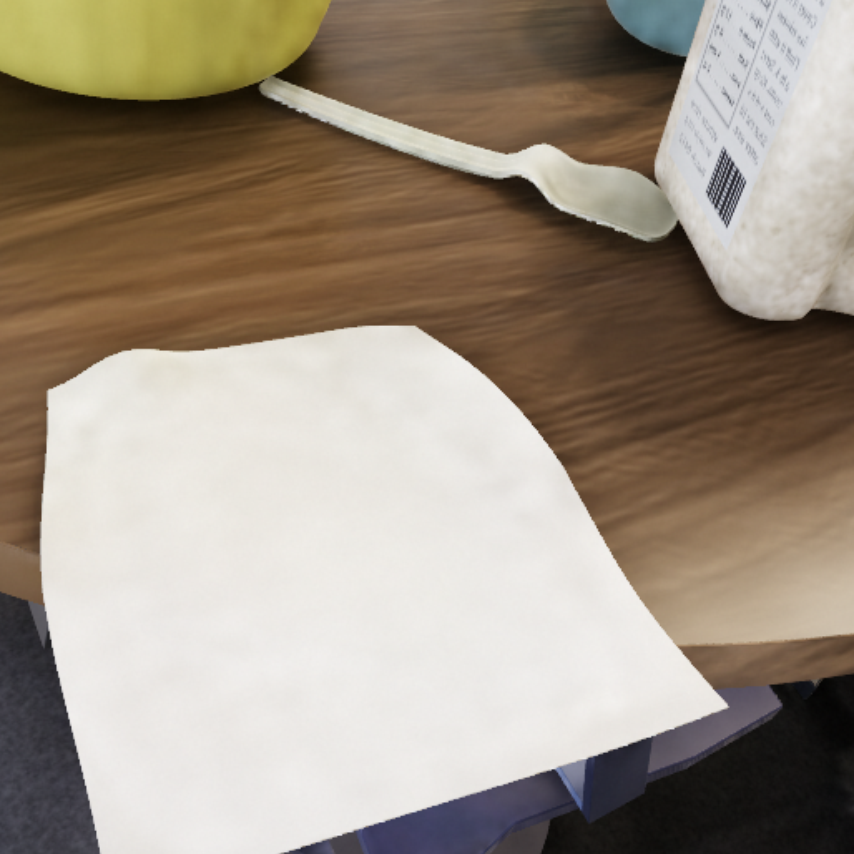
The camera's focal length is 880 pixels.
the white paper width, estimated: 0.114 m
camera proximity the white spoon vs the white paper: The white paper
